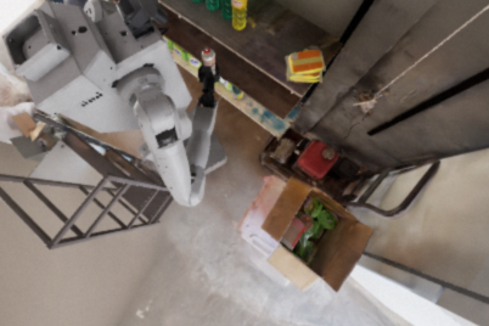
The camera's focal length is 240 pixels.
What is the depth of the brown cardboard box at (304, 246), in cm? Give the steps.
Physical span ~ 48.6 cm
Edges: (284, 276), (336, 202)
Apparent span = sqrt((336 - 284)**2 + (276 - 202)**2) = 90 px
Depth = focal length * physical span / apparent span = 240 * 48.6 / 90 = 129.6 cm
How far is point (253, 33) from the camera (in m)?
1.081
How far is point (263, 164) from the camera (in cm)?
209.7
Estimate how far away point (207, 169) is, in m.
1.910
